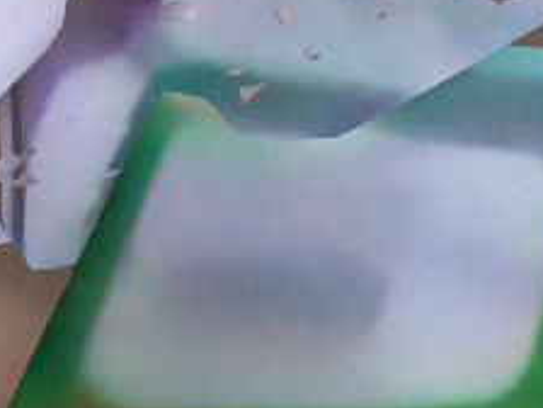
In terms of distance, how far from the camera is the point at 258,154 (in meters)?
0.284

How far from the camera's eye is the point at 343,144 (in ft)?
0.954

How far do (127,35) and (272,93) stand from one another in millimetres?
26

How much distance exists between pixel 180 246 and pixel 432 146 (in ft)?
0.171

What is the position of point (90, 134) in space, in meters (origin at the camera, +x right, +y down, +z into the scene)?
(-0.028, -0.011, 0.278)

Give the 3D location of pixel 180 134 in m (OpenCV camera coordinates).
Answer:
(-0.014, -0.011, 0.282)

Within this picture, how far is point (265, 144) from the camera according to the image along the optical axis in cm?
28.6

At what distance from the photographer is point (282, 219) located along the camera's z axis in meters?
0.277

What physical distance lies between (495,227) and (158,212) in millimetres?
56

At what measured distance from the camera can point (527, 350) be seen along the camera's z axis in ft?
0.899

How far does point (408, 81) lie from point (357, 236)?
3.6cm

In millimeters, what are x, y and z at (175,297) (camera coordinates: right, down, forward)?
(-14, 14, 261)

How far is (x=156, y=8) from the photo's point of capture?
0.972 feet

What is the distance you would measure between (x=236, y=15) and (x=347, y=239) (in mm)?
47

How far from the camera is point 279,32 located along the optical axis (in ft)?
0.987

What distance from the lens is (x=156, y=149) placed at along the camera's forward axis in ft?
0.914

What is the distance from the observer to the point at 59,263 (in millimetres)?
266

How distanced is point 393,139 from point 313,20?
0.026 meters
